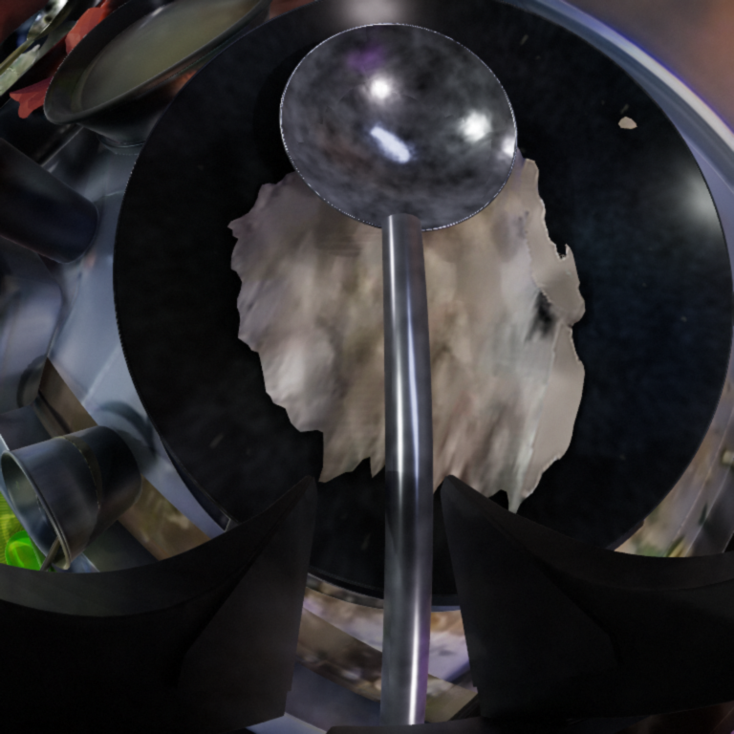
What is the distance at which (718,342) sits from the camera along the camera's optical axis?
149mm

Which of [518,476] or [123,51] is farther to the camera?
[123,51]

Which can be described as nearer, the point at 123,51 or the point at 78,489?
the point at 78,489

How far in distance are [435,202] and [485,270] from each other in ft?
0.183

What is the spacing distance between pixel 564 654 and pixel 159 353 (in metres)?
0.186

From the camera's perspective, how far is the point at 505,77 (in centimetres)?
18.8

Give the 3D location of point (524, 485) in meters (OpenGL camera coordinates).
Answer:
(0.087, -0.066, -0.177)

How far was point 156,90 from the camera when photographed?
0.198 meters

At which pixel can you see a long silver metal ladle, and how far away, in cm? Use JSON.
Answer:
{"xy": [376, 134], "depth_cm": 18.1}

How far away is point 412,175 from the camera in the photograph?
0.186 m

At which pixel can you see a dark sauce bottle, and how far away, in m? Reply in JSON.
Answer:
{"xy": [25, 184], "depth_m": 0.165}

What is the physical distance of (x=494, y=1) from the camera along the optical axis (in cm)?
14.4

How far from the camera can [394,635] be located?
122 mm

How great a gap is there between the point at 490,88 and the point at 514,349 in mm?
158

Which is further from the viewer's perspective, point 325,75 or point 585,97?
point 585,97

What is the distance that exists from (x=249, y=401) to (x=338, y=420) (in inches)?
1.92

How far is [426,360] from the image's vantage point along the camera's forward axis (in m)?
0.145

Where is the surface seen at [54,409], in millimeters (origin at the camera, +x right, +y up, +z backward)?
(-340, -46, -284)

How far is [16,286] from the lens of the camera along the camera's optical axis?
0.619 ft
